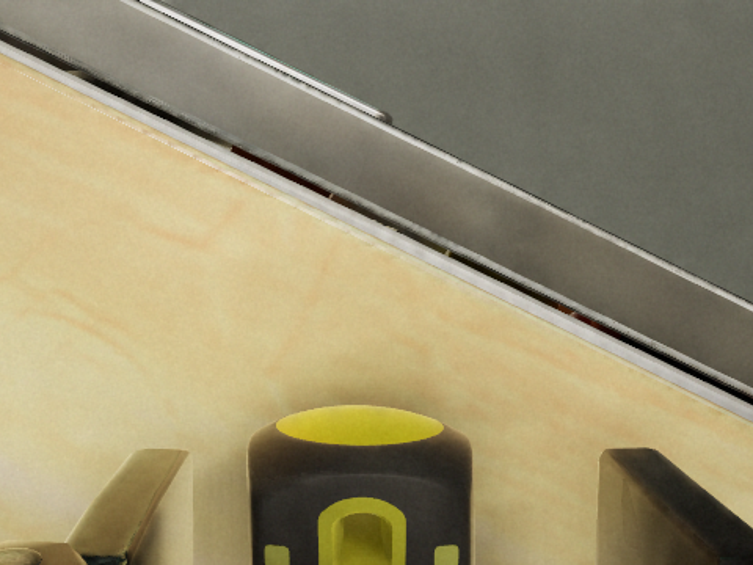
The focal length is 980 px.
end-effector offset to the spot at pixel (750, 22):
Right by 17.0 centimetres; up by 11.4 centimetres; forward by 30.3 centimetres
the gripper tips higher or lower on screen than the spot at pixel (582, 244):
Lower
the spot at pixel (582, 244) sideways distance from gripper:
Right by 4.4 centimetres
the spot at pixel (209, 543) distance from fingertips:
3.3 centimetres
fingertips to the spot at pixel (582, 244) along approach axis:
8.0 centimetres
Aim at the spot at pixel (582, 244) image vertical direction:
Up
